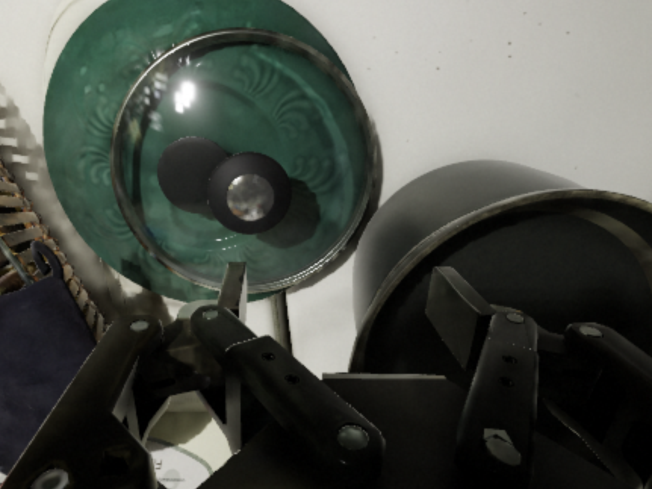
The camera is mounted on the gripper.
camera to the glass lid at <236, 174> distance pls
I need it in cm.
~25.4 cm

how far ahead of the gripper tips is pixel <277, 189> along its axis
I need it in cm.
~10.2 cm

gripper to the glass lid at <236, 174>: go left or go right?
left

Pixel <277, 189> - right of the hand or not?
nope

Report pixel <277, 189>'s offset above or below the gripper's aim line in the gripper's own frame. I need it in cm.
1.0 cm up

